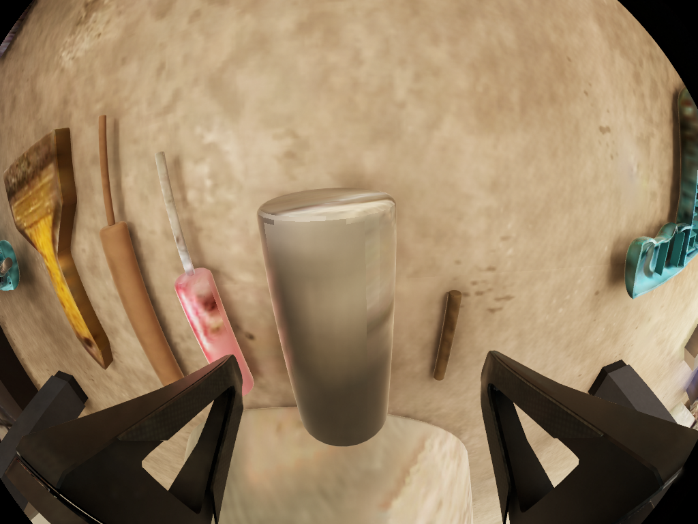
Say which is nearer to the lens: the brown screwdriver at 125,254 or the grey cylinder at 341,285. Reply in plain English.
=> For the brown screwdriver at 125,254 versus the grey cylinder at 341,285, closer to the camera is the grey cylinder.
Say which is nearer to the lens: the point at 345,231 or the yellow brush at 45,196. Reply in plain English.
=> For the point at 345,231 versus the yellow brush at 45,196, closer to the camera is the point at 345,231.
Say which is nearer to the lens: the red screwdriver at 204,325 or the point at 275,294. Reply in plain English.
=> For the red screwdriver at 204,325 versus the point at 275,294, closer to the camera is the point at 275,294.
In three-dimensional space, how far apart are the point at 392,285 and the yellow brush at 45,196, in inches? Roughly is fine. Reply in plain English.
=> A straight line from the point at 392,285 to the yellow brush at 45,196 would be 9 in long.
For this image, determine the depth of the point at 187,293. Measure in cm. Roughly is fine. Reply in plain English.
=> The point at 187,293 appears at a camera distance of 12 cm.
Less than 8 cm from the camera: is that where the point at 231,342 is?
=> No.
